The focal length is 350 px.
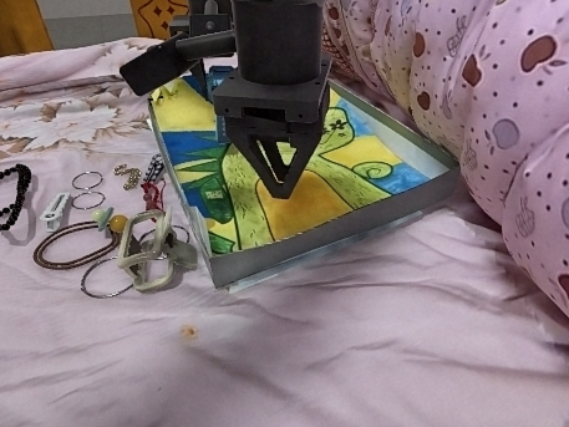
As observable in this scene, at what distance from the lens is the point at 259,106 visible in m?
0.20

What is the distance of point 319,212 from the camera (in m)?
0.34

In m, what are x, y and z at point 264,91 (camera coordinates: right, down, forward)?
(-0.012, -0.075, 0.210)

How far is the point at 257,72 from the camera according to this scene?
0.710ft

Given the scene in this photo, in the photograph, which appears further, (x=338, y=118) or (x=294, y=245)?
(x=338, y=118)

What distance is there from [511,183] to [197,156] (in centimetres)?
33.9

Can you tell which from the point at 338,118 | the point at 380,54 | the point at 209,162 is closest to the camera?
the point at 380,54

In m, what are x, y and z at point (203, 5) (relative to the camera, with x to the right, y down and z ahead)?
(-0.091, -0.236, 0.390)

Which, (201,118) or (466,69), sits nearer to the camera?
(466,69)

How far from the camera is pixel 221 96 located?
20.6cm

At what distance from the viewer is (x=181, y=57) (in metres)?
0.24

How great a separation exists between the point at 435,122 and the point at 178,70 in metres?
0.22

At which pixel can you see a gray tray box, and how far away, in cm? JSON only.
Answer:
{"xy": [374, 218], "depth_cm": 31.1}

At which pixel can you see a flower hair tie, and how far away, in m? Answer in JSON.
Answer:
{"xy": [120, 224], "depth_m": 0.332}

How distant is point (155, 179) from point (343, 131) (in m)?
0.24

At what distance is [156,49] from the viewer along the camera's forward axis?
0.23 metres

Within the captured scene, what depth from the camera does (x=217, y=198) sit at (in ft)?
1.20

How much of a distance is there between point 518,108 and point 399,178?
175 millimetres

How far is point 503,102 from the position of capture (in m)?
0.21
